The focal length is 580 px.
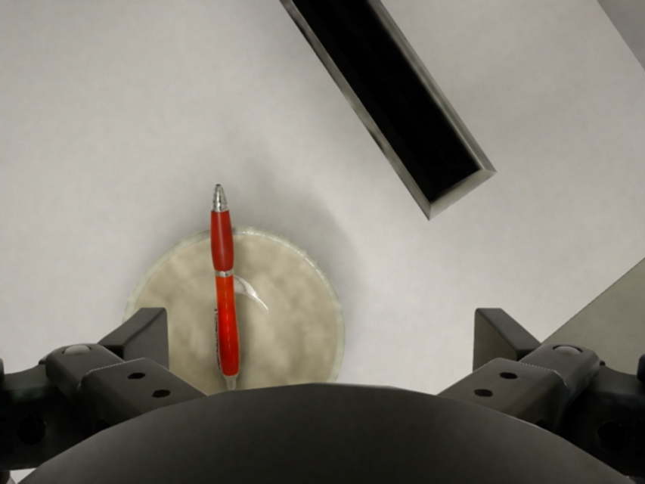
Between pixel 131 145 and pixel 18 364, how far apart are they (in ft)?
0.530

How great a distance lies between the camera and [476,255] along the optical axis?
448 millimetres

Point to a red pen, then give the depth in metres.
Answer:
(224,252), 0.339 metres

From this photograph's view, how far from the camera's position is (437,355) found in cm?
43.0

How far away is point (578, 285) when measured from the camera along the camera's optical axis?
0.462m

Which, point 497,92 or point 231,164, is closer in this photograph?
point 231,164

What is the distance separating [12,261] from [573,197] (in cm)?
41.9

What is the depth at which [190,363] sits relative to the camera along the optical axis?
1.259 feet

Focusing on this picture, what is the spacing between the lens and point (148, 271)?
1.101ft

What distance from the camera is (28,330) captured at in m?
0.376

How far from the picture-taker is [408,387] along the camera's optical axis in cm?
42.2

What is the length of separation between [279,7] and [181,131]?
12.4cm

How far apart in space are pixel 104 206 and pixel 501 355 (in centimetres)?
32.5

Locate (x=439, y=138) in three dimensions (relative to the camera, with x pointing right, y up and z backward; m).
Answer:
(0.098, 0.086, -0.487)

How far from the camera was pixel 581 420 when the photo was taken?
0.114m

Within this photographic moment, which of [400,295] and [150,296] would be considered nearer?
[150,296]

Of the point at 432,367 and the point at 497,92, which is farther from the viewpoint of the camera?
the point at 497,92

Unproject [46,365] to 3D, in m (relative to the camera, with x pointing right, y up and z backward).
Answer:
(-0.054, -0.024, -0.115)
